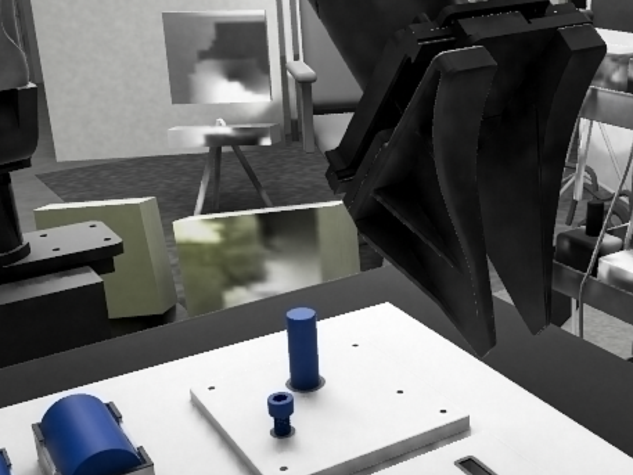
Where along the depth axis is the cart near [605, 93], counting from the camera?
~1.356 m
In this image, which is closer: point [402, 176] or the small blue screw near [283, 411]?
Point [402, 176]
In this image, which is closer: point [425, 309] or point [475, 56]?
Point [475, 56]
Distance of point [579, 162] from the lens?
~1.546 m
Looking at this photo, would you say point [400, 42] is nearer to the camera than point [254, 413]?
Yes
What's the camera depth reading for point [507, 396]?
~0.473 m
What's the length of the vector from the cart near [605, 93] to the small blue screw near [283, 411]?
~1.084 m
How far does point [507, 396] sit from point [400, 42]?
~0.236 m
